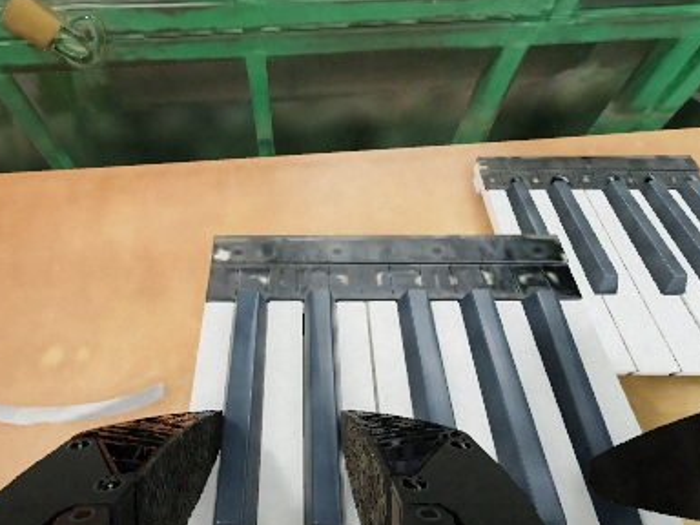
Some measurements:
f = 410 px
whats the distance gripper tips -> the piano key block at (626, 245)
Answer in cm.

About 26.5 cm straight-line.

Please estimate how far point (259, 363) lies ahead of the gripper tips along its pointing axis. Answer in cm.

0.9 cm ahead.

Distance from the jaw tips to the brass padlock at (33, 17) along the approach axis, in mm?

150 mm in the pointing direction.

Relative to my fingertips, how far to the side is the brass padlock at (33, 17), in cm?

18.9 cm to the left, more or less.

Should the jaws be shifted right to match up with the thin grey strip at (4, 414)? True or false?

False

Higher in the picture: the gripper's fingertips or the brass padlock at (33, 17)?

In the picture, the brass padlock at (33, 17) appears higher than the gripper's fingertips.

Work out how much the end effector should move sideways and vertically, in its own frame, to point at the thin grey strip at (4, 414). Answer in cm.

Move 17.4 cm to the left and 2.9 cm down.

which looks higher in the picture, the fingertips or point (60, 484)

In the picture, the fingertips appear higher than point (60, 484).

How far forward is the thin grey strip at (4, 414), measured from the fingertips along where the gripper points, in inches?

That'd be 3.9 in.

